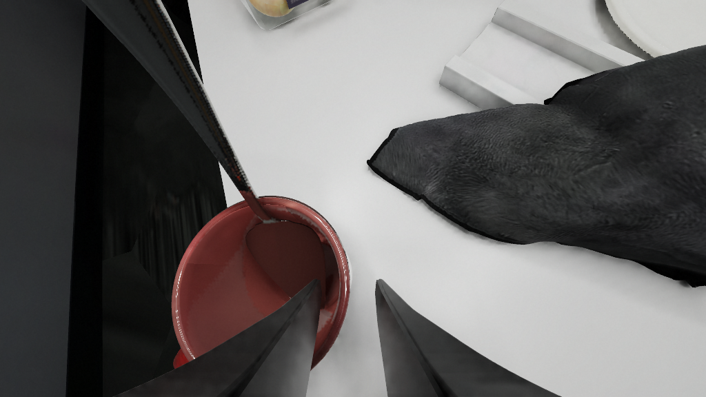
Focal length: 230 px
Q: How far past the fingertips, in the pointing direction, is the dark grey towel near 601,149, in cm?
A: Approximately 10.1 cm.
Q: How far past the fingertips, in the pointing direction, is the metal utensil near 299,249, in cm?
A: Approximately 4.0 cm.
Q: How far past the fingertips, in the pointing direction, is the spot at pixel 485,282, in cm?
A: Approximately 5.4 cm.
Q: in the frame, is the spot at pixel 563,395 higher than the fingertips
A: No.
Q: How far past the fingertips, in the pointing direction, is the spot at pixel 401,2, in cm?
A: Approximately 31.8 cm.
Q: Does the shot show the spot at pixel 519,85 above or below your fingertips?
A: In the shot, the spot at pixel 519,85 is above the fingertips.
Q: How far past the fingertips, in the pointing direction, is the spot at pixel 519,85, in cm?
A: Approximately 19.4 cm.
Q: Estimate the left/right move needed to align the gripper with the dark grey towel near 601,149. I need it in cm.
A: That's 19.0 cm right.
